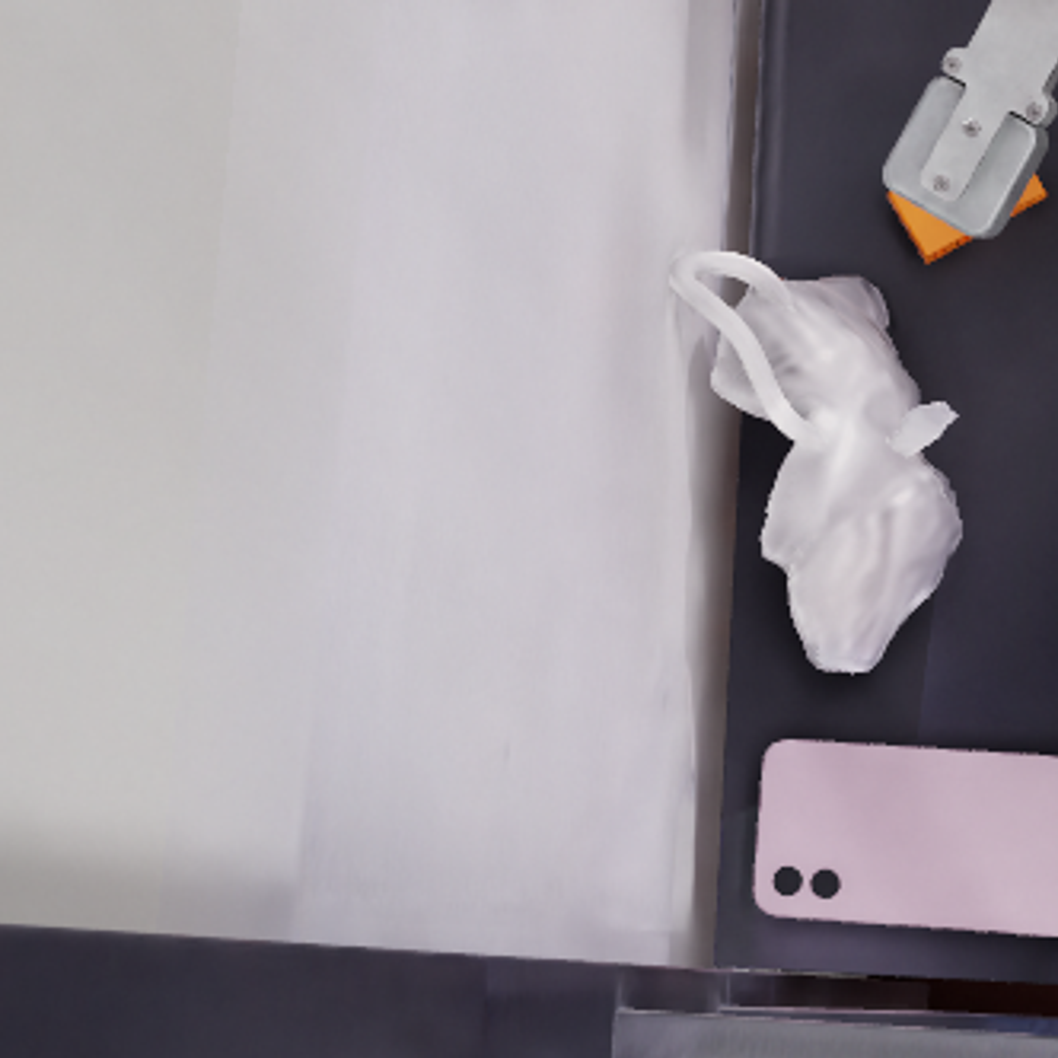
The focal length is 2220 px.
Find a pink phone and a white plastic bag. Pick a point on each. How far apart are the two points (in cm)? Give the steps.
Pink phone: pixel (884, 865), depth ≈ 87.1 cm
White plastic bag: pixel (842, 521), depth ≈ 84.6 cm
Offset in the image plane ≈ 13.5 cm
Depth offset = 87.1 - 84.6 = 2.5 cm
Distance = √(offset in the image plane² + depth offset²) = √(13.5² + 2.5²) = 13.7 cm
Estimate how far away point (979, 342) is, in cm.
91.2
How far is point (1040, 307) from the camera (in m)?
0.912
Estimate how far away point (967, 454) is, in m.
0.905
